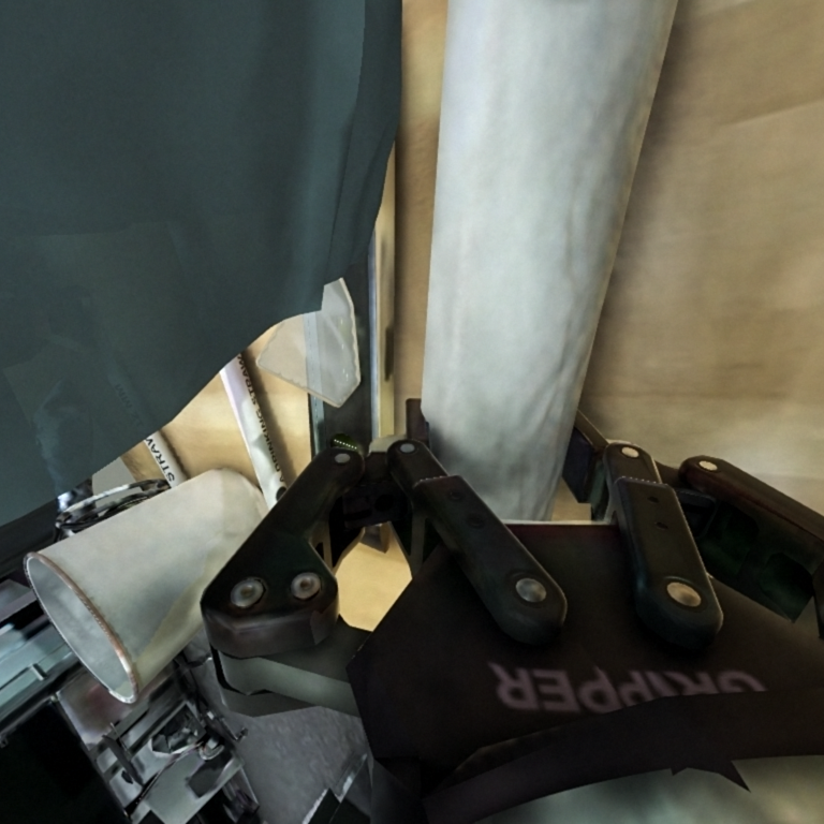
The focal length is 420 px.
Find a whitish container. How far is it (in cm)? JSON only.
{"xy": [151, 560], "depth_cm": 22.4}
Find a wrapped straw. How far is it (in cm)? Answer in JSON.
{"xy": [271, 469], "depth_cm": 24.9}
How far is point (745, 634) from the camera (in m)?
0.070
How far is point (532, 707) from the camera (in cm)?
5.9
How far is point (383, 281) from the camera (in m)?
0.169
